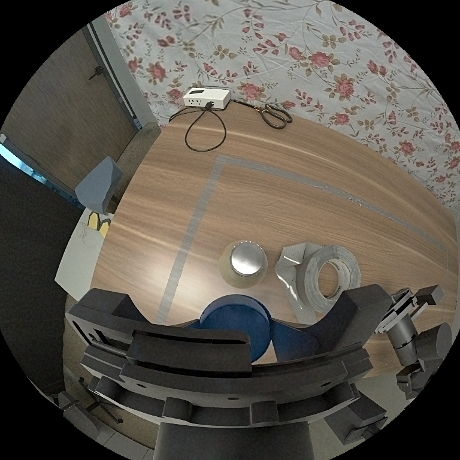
Query: Compute the lateral displacement of the grey duct tape seen at (303, 285) from the center of the fingertips.
Result: Close to 4.9 inches right.
Query: How far ahead of the fingertips, along the gripper's axis, is the grey duct tape seen at (303, 285)?
Result: 4.8 inches in the pointing direction.
